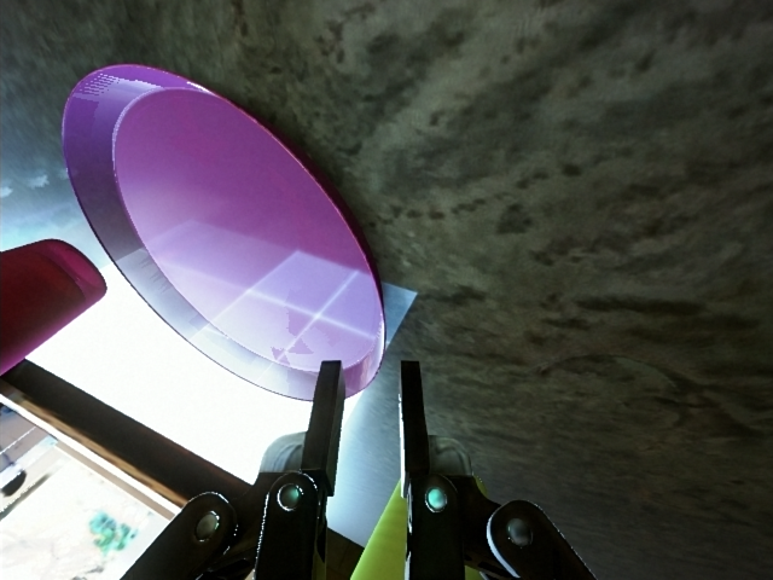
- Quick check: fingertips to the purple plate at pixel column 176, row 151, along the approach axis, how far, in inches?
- 3.3in in the pointing direction.
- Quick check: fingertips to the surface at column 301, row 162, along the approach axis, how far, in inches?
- 1.4in in the pointing direction.
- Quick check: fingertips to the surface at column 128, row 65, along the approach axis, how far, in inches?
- 2.4in in the pointing direction.
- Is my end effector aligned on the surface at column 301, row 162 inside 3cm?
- No.
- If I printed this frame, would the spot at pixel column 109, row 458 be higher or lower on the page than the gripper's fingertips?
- In the frame, the spot at pixel column 109, row 458 appears lower than the gripper's fingertips.
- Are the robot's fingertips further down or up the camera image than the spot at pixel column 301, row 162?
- The robot's fingertips are further down in the camera image.
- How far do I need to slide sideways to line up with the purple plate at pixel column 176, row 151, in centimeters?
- 9.1cm left.
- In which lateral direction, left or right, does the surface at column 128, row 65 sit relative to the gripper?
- left
